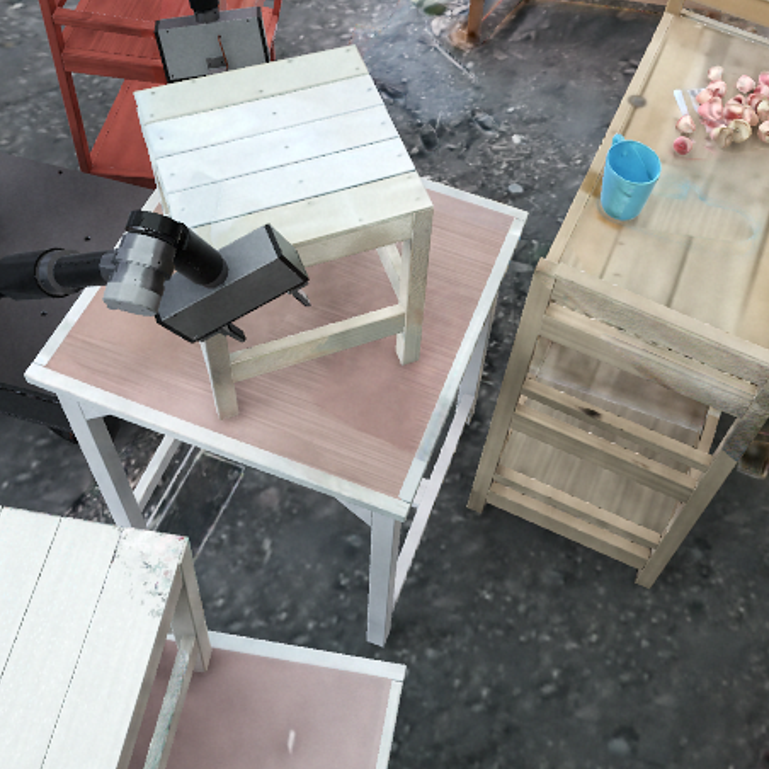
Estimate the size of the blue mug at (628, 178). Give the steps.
Actual size ≈ 12.8 cm
Endpoints: (614, 217), (641, 143)
Size in the image = √((641 − 614)² + (217 − 143)²) = 79 px
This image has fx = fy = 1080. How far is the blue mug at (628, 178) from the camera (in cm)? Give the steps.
Depth = focal length × actual size ÷ size in the image = 1080 × 12.8 ÷ 79 = 175.0 cm
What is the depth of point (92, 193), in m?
2.230
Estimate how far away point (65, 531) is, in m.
1.078
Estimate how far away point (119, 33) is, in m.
2.191
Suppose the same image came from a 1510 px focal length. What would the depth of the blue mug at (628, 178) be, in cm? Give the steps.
Depth = focal length × actual size ÷ size in the image = 1510 × 12.8 ÷ 79 = 244.7 cm
